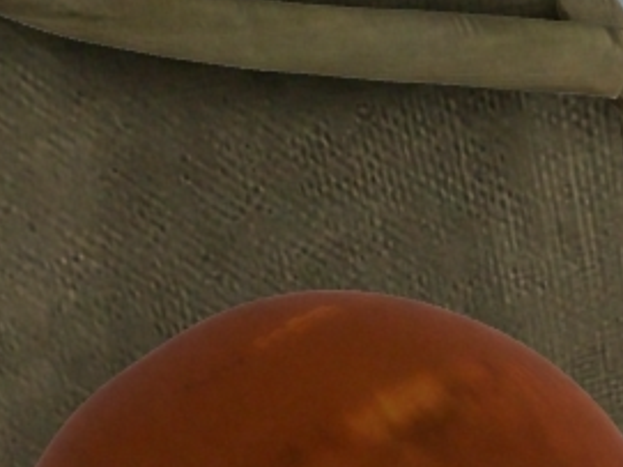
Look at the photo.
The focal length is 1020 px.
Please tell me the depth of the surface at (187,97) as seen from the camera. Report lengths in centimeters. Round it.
22 cm
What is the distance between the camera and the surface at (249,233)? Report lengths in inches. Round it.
9 in
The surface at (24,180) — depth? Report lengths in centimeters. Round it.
22 cm
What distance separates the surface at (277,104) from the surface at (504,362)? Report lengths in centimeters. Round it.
11 cm
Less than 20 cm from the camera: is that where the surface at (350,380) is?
yes
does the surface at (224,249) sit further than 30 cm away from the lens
no
